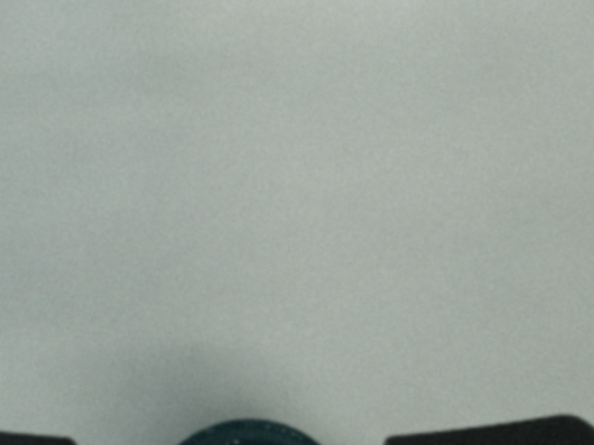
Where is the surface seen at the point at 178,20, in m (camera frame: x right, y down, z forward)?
(-0.094, -0.164, 0.468)

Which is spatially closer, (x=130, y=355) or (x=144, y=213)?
(x=130, y=355)

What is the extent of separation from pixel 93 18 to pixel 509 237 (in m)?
0.37

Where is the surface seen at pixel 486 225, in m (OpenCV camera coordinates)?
(0.133, 0.004, 0.416)

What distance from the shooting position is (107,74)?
44.4 cm

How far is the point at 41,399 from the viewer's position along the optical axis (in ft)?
1.14

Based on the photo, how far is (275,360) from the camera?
371mm

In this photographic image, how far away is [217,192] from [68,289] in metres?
0.12

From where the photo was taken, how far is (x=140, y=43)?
457 millimetres

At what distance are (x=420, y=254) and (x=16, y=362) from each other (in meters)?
0.27

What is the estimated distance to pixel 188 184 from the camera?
0.41m

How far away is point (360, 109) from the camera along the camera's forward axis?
445mm

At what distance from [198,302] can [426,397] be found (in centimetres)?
15.6

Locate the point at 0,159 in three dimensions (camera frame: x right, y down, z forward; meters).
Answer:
(-0.217, -0.044, 0.409)

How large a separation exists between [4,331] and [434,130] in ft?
1.09

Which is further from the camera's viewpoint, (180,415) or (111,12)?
(111,12)

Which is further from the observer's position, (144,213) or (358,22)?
(358,22)

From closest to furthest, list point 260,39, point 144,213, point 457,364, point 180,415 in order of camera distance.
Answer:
point 180,415
point 457,364
point 144,213
point 260,39

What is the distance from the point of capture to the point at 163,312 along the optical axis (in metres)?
0.38

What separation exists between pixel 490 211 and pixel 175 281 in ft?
0.73

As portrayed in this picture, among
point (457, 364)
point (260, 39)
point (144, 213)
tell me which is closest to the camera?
point (457, 364)

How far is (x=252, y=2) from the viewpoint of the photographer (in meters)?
0.48

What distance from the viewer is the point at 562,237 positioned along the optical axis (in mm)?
416
